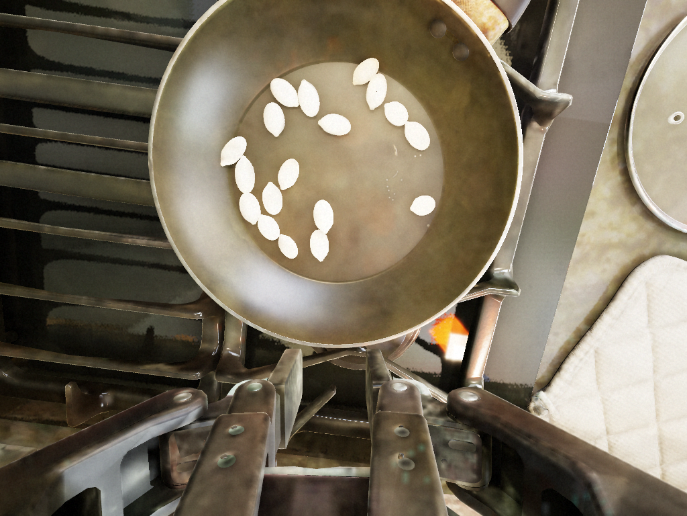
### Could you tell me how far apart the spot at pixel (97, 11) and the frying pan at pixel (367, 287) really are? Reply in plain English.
The distance is about 0.292 meters.

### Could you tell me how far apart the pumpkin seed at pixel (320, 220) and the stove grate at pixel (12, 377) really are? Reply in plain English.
The distance is about 0.313 meters.

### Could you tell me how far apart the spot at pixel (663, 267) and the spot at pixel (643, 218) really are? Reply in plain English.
The distance is about 0.045 meters.

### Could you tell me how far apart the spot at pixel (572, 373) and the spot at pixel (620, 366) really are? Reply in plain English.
The distance is about 0.043 meters.

